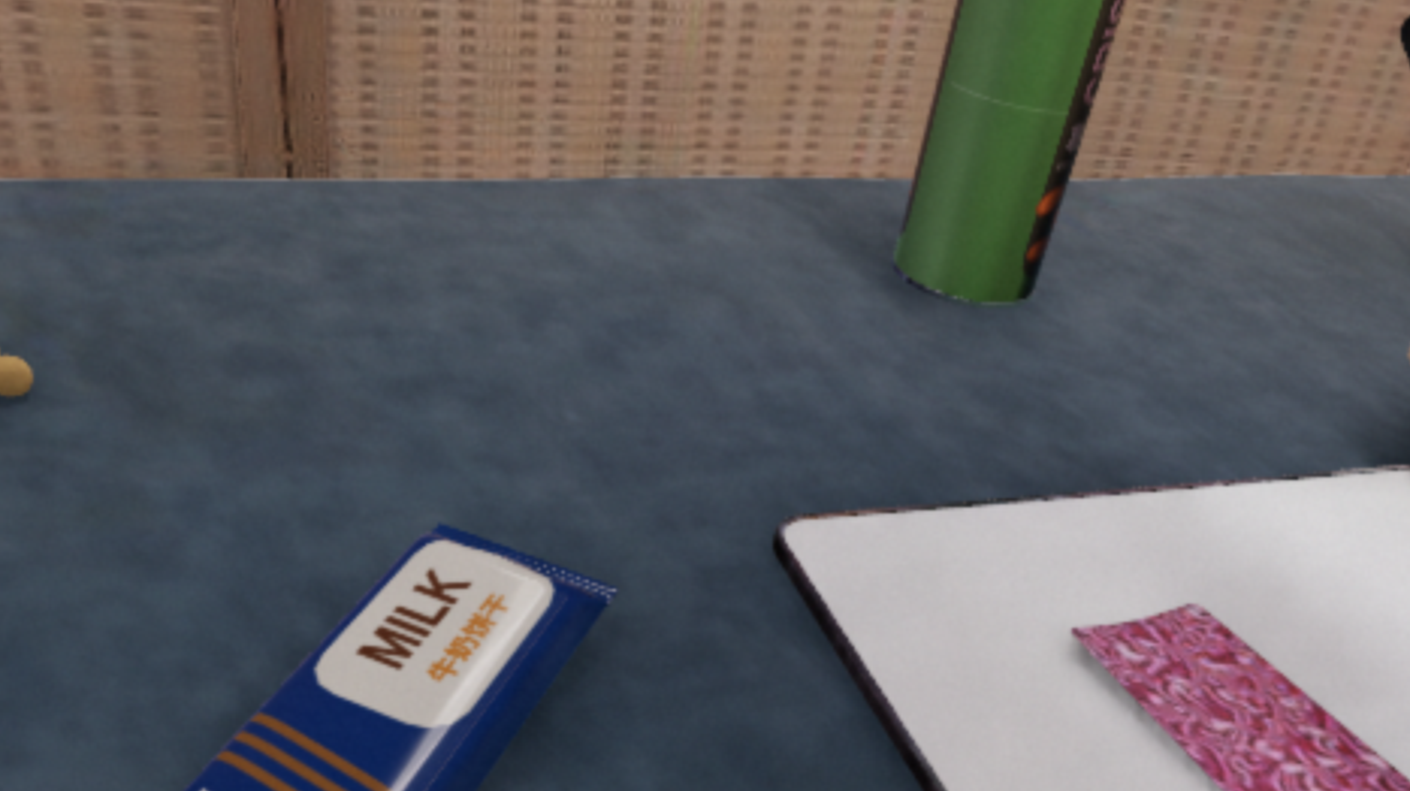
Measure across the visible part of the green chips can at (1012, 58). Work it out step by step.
Physical size ≈ 6.9 cm
Endpoints: (945, 42), (1101, 81)
Apparent size = sqrt((1101 - 945)^2 + (81 - 42)^2) = 161 px
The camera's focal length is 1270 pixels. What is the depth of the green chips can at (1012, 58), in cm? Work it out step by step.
Distance = focal length * physical size / apparent size = 1270 * 6.9 / 161 = 54.4 cm
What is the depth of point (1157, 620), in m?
0.40
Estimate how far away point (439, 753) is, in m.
0.28
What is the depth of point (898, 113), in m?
0.95
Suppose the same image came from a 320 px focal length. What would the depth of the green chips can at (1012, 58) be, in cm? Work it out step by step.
Distance = focal length * physical size / apparent size = 320 * 6.9 / 161 = 13.7 cm
